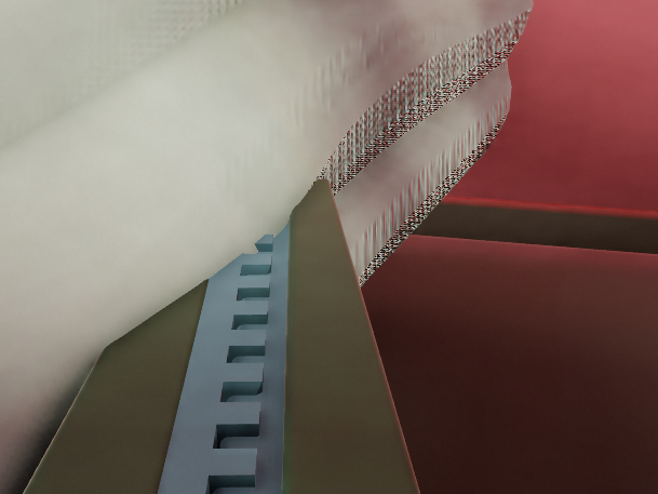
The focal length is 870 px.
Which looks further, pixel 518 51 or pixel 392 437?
pixel 518 51

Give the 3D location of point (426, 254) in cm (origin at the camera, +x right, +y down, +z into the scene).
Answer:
(3.1, 0.2, 28.1)

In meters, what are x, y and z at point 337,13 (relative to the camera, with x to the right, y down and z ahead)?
(0.001, -0.024, 0.091)

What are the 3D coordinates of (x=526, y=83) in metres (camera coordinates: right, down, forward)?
(0.072, -0.060, 0.320)

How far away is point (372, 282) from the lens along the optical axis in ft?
0.84

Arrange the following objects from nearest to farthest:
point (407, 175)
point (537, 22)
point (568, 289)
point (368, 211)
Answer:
point (368, 211)
point (407, 175)
point (568, 289)
point (537, 22)

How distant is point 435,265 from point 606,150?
0.10 meters

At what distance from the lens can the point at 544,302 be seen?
0.24 m

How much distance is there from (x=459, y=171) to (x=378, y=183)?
0.08 meters

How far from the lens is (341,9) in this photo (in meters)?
0.09

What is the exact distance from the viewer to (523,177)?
0.34 meters

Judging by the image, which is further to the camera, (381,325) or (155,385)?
(381,325)

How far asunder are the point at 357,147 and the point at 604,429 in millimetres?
115

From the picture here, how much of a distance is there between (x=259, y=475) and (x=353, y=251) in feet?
0.26

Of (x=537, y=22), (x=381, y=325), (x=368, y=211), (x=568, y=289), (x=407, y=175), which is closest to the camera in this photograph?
(x=368, y=211)

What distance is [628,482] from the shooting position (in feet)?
0.56

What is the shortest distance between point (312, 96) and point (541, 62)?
0.25 metres

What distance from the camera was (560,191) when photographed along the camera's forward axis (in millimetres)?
335

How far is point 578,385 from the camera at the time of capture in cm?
20.3

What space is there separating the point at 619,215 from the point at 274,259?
0.961ft

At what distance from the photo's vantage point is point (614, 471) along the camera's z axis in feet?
0.57

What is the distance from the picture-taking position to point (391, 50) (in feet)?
0.35

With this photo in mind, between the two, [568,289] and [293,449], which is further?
[568,289]
